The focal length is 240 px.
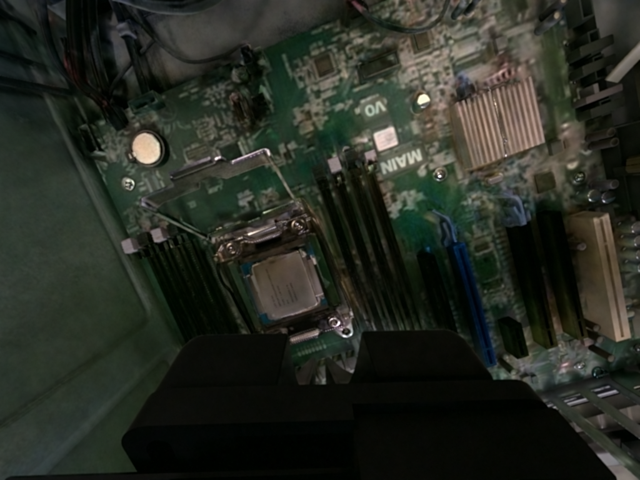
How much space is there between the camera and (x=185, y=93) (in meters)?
0.151

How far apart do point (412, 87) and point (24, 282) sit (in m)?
0.225

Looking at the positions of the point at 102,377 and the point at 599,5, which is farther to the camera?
the point at 599,5

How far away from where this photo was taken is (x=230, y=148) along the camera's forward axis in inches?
6.07

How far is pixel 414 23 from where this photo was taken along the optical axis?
142 millimetres

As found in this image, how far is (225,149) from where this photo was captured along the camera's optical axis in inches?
6.08

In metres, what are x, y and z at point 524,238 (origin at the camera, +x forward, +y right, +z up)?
(0.150, 0.129, 0.001)

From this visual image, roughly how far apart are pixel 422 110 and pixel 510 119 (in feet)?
0.165

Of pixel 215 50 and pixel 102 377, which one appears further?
pixel 215 50

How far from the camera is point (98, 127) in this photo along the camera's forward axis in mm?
155

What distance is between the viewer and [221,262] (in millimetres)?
165

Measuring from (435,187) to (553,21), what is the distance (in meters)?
0.104

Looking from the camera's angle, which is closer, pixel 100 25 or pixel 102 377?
pixel 102 377

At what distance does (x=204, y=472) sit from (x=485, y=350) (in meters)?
0.186

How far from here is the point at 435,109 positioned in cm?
14.9

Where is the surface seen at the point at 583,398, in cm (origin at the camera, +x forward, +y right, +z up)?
(18.1, 20.1, -12.1)

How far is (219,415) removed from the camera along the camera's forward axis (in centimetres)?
3.2
